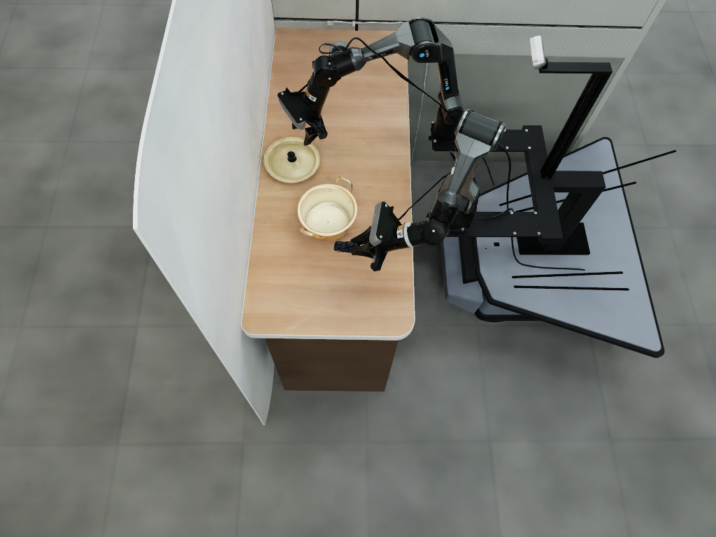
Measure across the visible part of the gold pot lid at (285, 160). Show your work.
Actual size ≈ 16.7 cm
Opposite edges: (263, 160), (320, 160)
Size in the image = 320 − 263 = 57 px
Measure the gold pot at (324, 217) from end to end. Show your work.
Actual size ≈ 16.5 cm
Opposite edges: (297, 217), (356, 203)
Size in the image = √((356 − 297)² + (217 − 203)²) = 61 px
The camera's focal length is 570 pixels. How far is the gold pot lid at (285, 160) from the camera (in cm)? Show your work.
Distance from the camera = focal length × actual size ÷ size in the image = 570 × 16.7 ÷ 57 = 167.0 cm
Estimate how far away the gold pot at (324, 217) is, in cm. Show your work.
Distance from the camera = focal length × actual size ÷ size in the image = 570 × 16.5 ÷ 61 = 154.2 cm
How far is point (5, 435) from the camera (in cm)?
206.3
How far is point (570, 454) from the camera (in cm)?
208.5
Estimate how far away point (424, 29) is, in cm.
138.3
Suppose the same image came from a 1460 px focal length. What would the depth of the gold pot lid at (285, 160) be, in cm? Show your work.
Distance from the camera = focal length × actual size ÷ size in the image = 1460 × 16.7 ÷ 57 = 427.8 cm
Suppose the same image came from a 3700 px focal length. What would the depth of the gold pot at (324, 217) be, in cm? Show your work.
Distance from the camera = focal length × actual size ÷ size in the image = 3700 × 16.5 ÷ 61 = 1000.8 cm
